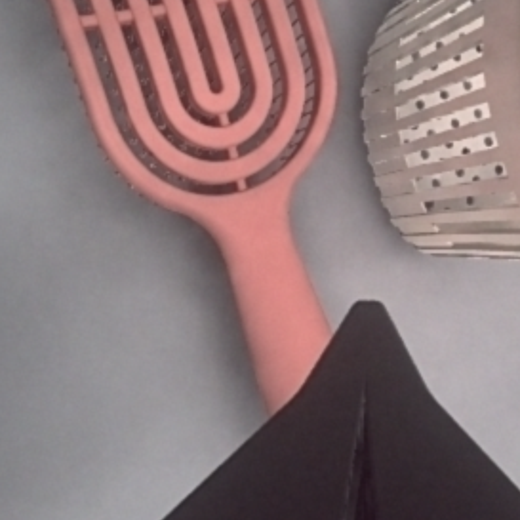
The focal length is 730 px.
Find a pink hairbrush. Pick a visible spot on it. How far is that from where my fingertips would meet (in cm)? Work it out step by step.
Where the fingertips would meet: pixel (368, 329), depth ≈ 11.9 cm
Pink hairbrush: pixel (288, 336), depth ≈ 21.6 cm
Ahead = object depth - fingertip depth = 21.6 - 11.9 = 9.7 cm
Right of the fingertips ≈ -2.4 cm
Down from the fingertips ≈ 1.9 cm
Total distance = √(ahead² + right² + down²) = √(9.7² + (-2.4)² + 1.9²) = 10.2 cm
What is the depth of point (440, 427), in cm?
7.4
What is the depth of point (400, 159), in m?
0.24
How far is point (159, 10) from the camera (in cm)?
20.0
